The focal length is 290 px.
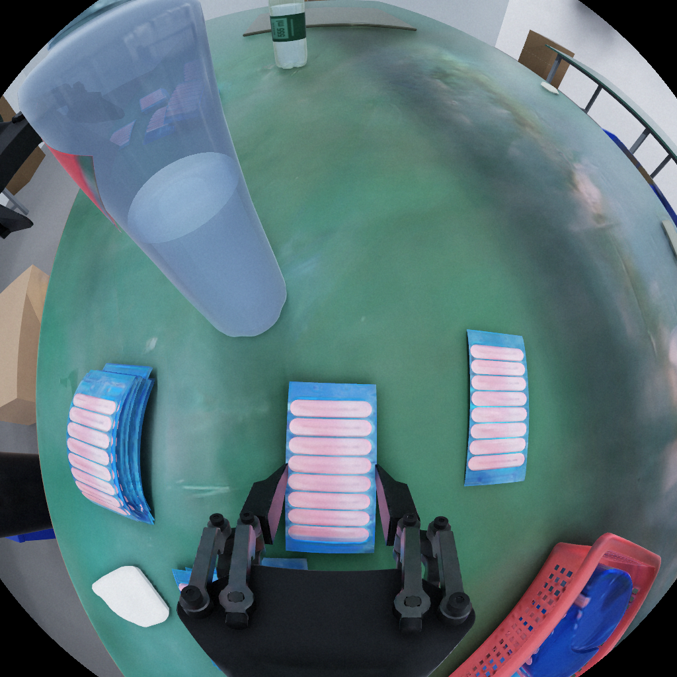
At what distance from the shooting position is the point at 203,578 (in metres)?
0.06

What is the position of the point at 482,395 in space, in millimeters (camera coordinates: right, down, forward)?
(105, 42, 188)

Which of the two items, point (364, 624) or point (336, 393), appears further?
point (336, 393)

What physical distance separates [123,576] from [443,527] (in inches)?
10.02

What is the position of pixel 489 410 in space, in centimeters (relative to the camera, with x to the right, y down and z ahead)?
(11.0, 5.3, 18.4)

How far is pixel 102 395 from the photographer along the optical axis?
15.3 cm

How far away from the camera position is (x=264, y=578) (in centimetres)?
7.0

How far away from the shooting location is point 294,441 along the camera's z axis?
0.17 meters

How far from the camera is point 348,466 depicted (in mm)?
163

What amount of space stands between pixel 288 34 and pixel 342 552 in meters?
0.69

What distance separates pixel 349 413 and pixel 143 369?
0.16 meters

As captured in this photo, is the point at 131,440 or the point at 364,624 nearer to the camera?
the point at 364,624

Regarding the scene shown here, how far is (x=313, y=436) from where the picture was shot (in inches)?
6.69

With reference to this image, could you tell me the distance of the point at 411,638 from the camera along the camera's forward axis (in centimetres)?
4.7

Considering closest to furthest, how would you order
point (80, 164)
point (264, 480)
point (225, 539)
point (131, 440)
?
1. point (80, 164)
2. point (225, 539)
3. point (264, 480)
4. point (131, 440)

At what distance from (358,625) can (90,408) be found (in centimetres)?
20.7

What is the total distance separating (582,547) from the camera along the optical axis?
119 millimetres

